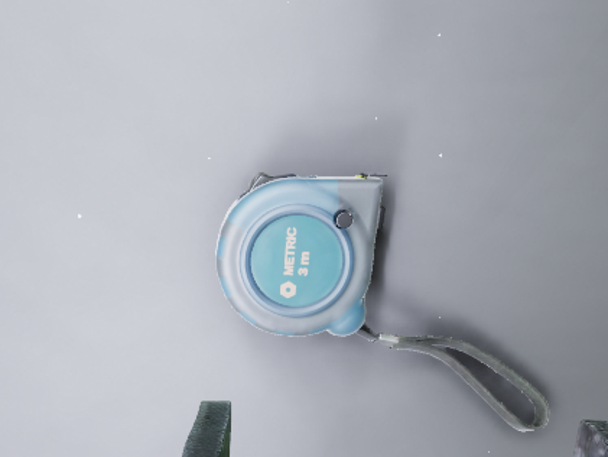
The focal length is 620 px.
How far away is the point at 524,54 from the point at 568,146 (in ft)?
0.134

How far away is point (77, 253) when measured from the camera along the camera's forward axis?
0.257m

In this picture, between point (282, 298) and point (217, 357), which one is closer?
point (282, 298)

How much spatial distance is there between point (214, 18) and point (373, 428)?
18.5 cm

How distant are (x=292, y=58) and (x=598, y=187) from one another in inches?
5.32

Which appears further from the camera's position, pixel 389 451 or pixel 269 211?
pixel 389 451

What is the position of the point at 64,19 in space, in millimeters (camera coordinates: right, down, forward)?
(-93, -80, 245)

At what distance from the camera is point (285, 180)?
22.6cm

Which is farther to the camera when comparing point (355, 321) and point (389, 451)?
point (389, 451)

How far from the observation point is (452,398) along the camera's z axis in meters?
0.271

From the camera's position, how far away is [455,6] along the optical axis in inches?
9.83

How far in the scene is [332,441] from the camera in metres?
0.272

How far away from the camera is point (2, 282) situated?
0.845 feet

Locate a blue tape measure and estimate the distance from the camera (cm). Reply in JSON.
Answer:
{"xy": [283, 261], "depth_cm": 22.7}

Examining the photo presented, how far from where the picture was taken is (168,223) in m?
0.257

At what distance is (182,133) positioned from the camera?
25.2cm

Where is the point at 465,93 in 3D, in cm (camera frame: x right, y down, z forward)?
(6.4, -5.3, 25.4)

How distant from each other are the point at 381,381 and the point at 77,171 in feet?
0.515
